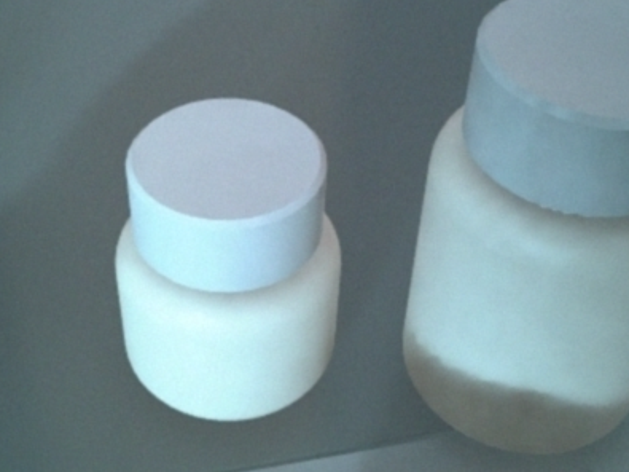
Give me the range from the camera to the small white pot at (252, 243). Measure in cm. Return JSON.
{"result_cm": 15.3}
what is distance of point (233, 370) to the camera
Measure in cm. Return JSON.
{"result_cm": 16.8}
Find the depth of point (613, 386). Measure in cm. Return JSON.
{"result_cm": 16.6}
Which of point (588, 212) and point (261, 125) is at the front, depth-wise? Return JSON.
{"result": "point (588, 212)"}
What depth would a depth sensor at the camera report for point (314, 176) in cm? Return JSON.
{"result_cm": 15.8}
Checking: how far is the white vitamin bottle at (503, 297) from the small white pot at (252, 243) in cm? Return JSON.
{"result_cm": 3.7}
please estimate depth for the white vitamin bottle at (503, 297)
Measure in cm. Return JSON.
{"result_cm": 15.3}
